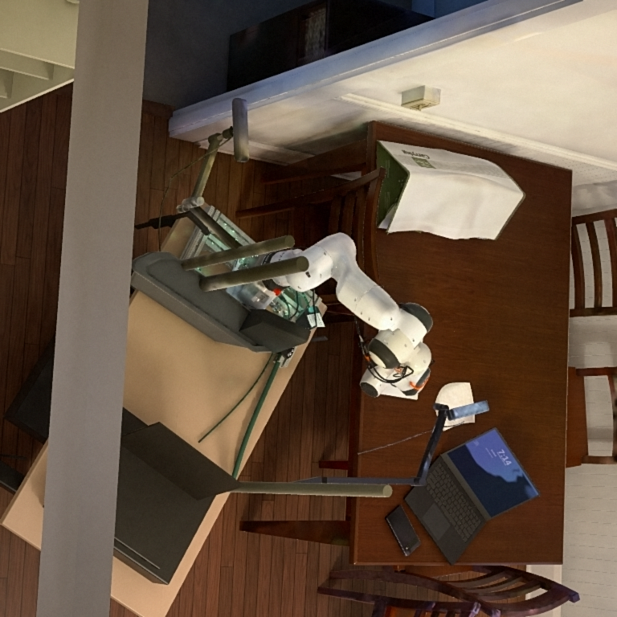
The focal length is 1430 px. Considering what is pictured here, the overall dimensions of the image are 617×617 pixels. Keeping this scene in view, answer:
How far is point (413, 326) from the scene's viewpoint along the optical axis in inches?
165.54

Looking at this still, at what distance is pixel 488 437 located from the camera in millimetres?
4973

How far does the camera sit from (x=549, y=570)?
20.325 feet

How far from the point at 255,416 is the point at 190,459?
472 millimetres

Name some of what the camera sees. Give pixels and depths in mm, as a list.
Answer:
- dark grey tray [198, 312]: 4266 mm
- laptop [493, 468]: 5026 mm
- light switch box [414, 100]: 4591 mm
- chair [531, 608]: 5013 mm

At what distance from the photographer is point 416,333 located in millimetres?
4210

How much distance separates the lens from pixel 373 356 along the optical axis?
13.814ft

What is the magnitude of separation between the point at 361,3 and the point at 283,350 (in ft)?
4.45

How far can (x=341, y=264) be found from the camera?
13.946 feet

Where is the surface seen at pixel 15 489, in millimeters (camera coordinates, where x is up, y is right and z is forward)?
(-604, -977, 4762)

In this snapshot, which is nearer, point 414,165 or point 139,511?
point 139,511

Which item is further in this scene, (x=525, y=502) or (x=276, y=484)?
(x=525, y=502)

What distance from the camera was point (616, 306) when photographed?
18.335 ft

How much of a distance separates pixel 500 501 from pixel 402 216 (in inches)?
42.61

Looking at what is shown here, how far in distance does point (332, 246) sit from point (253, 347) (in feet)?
1.31

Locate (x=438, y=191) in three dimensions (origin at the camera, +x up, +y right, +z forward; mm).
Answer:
(405, 449, 4942)

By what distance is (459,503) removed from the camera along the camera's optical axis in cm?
505.4

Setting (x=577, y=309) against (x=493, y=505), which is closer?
(x=493, y=505)
